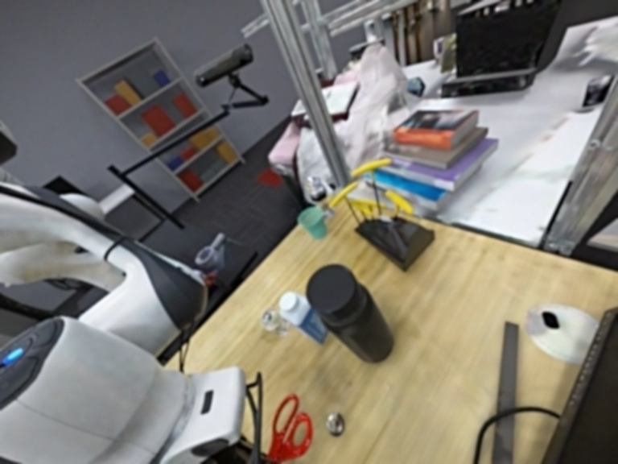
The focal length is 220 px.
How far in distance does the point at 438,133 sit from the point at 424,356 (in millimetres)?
558

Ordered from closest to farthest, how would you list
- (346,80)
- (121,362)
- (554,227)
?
1. (121,362)
2. (554,227)
3. (346,80)

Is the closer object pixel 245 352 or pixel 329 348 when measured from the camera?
pixel 329 348

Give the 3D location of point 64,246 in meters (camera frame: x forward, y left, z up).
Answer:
(0.561, 0.621, -0.036)

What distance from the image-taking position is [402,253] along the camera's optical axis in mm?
488

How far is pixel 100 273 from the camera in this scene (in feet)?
2.03

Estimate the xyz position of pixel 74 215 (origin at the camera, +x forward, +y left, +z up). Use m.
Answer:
(0.245, 0.260, 0.018)

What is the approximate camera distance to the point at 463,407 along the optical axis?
13.16 inches

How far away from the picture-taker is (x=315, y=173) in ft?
3.10

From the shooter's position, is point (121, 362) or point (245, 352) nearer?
point (121, 362)

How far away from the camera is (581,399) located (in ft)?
0.78

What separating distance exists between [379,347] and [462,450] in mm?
160

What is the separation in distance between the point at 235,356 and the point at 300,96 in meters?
0.76

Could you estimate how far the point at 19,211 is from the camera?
9.42 inches

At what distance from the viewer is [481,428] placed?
0.30 metres

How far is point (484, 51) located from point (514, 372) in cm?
107.6

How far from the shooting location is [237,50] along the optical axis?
546 mm
